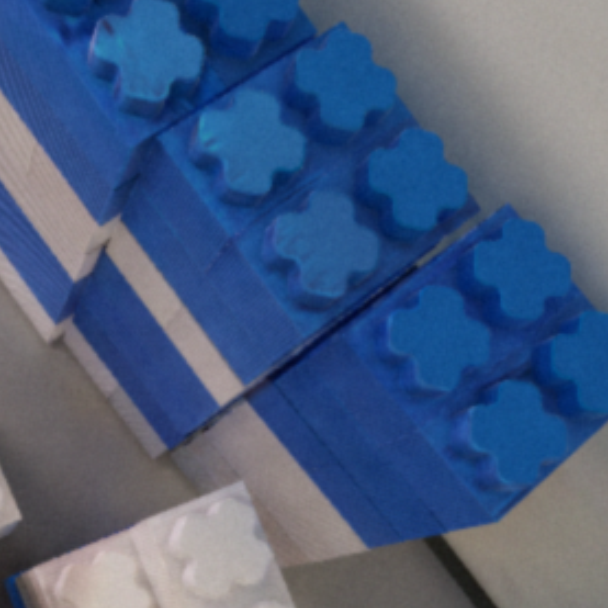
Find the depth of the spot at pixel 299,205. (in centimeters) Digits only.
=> 158
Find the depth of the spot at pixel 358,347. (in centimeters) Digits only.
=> 156
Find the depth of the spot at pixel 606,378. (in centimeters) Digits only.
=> 159
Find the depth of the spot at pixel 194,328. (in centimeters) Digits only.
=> 184
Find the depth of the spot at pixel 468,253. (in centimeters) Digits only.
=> 160
